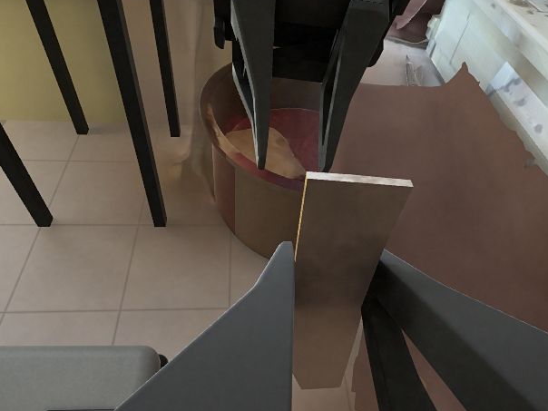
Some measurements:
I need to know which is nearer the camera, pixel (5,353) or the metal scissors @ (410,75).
the metal scissors @ (410,75)

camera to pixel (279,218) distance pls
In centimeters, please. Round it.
roughly 106 centimeters

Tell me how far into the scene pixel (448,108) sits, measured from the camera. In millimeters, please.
roughly 359 millimeters

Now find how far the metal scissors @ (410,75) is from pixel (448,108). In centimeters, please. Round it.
roughly 10 centimeters

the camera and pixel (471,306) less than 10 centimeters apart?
yes

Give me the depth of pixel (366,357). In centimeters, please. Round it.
roughly 24 centimeters

